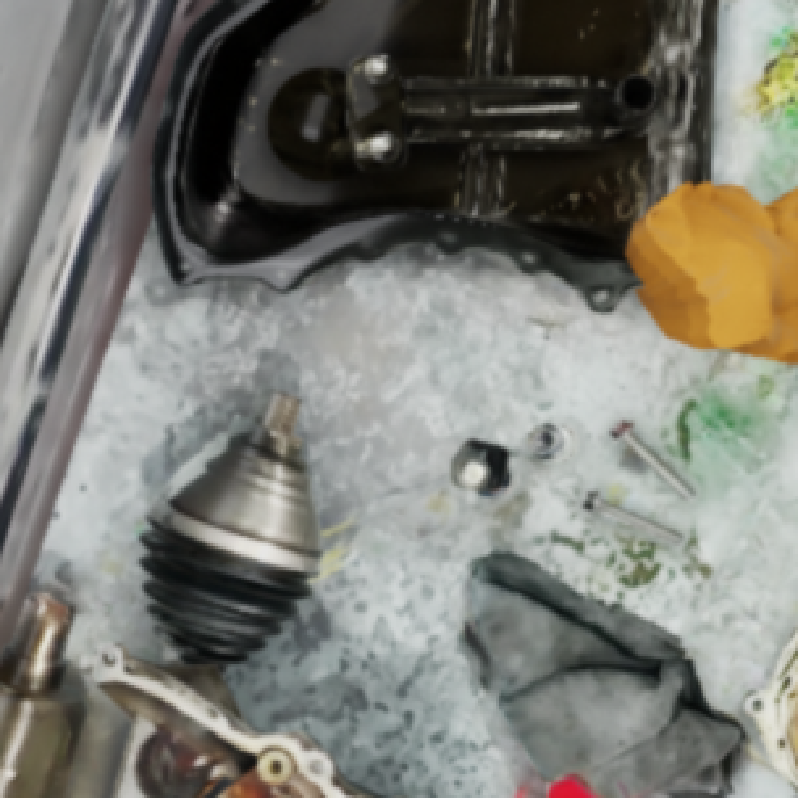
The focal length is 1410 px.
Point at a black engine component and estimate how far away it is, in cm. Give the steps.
Pixel: (381, 108)
Opposite edges: (268, 128), (653, 81)
Size in the image = sqrt((653 - 268)^2 + (128 - 81)^2) = 388 px
True size: about 23.2 cm
Depth = focal length * true size / size in the image = 1410 * 23.2 / 388 = 84.3 cm
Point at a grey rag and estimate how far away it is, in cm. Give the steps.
Pixel: (628, 691)
Opposite edges: (480, 637), (732, 782)
Size in the image = sqrt((732 - 480)^2 + (782 - 637)^2) = 291 px
True size: about 17.6 cm
Depth = focal length * true size / size in the image = 1410 * 17.6 / 291 = 85.3 cm
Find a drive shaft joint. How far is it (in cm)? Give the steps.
Pixel: (253, 528)
Opposite edges: (217, 436), (243, 663)
Size in the image = sqrt((243 - 217)^2 + (663 - 436)^2) = 228 px
True size: about 13.4 cm
Depth = focal length * true size / size in the image = 1410 * 13.4 / 228 = 82.9 cm
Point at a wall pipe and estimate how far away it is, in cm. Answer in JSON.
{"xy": [22, 381], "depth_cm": 72.0}
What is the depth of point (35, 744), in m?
0.83
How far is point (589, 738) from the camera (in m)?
0.83
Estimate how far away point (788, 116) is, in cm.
85.6
